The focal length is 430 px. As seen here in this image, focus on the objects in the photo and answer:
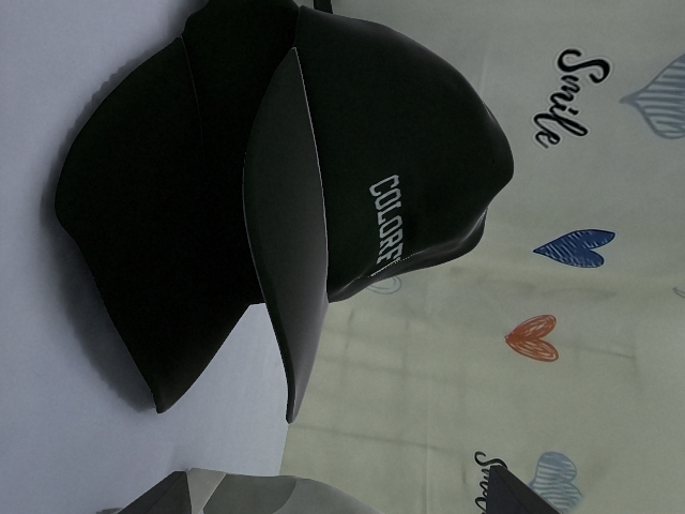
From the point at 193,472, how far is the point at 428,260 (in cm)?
20.3

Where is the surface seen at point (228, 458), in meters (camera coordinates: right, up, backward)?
(-0.094, -0.167, -0.359)

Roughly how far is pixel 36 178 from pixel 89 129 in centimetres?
2.7

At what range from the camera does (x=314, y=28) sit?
21.1 centimetres

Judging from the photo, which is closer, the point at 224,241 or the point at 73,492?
the point at 73,492

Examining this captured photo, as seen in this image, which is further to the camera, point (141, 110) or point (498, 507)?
point (141, 110)

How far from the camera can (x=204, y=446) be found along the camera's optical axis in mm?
308

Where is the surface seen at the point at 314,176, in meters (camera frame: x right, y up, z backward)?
(-0.013, 0.037, -0.199)

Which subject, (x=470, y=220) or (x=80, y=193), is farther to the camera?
(x=470, y=220)

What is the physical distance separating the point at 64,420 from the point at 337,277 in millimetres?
141

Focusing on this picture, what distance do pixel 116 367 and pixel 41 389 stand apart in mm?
43

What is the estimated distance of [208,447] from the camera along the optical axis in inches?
12.35

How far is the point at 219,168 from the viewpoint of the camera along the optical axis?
22.0cm

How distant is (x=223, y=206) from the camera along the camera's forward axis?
0.224m

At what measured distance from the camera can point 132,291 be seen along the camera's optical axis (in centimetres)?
17.0

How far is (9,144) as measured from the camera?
135mm

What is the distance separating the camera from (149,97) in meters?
0.185
